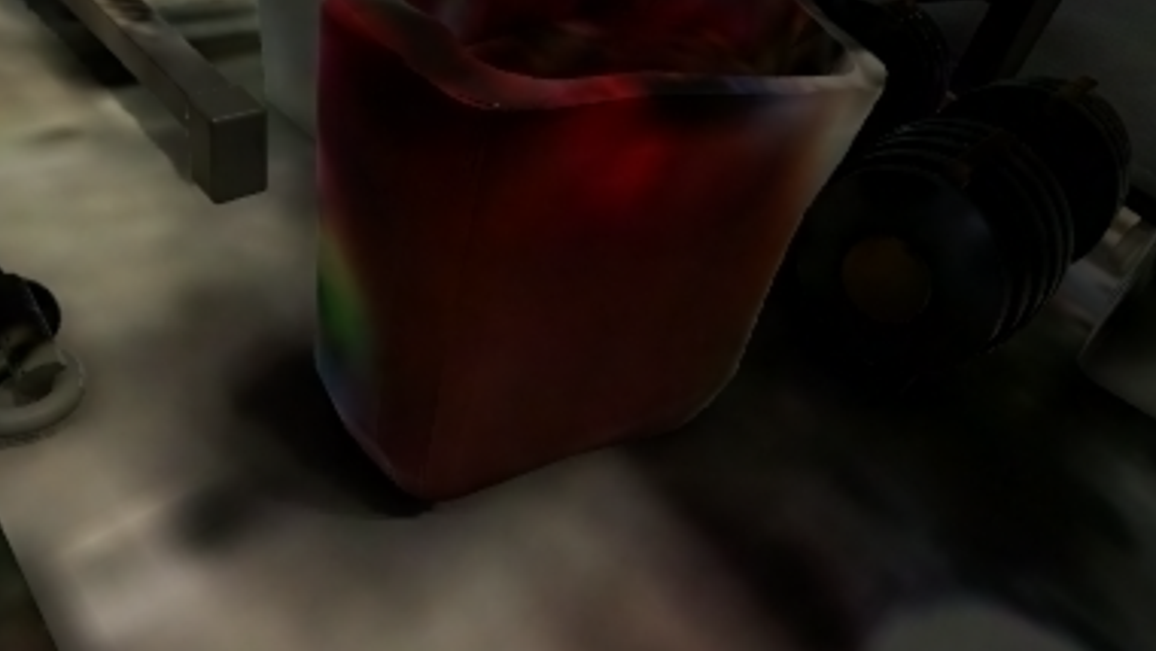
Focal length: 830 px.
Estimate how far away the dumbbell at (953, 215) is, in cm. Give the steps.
Real span ≈ 18.7 cm
Opposite edges: (894, 131), (1028, 322)
Span in pixels = √((1028 − 894)² + (322 − 131)²) = 233 px
Depth = focal length × real span ÷ span in pixels = 830 × 18.7 ÷ 233 = 66.6 cm
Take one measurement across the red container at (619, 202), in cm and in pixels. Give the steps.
Real span ≈ 27.8 cm
Opposite edges: (317, 212), (805, 212)
Span in pixels = 805 − 317 = 488 px
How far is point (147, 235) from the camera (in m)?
0.648
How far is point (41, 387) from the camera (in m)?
0.514
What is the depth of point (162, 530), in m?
0.473
